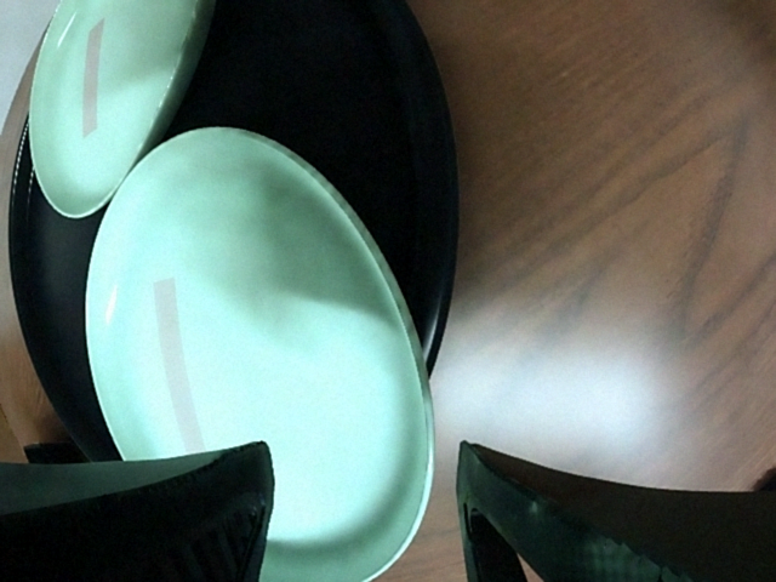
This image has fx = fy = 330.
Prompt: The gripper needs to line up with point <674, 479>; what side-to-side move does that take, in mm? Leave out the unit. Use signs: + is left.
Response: -147

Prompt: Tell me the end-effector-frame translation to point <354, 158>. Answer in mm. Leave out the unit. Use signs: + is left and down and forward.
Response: [6, -82, 49]

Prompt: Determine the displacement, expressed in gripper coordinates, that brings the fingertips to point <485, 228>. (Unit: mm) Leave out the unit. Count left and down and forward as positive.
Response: [-37, -57, 46]

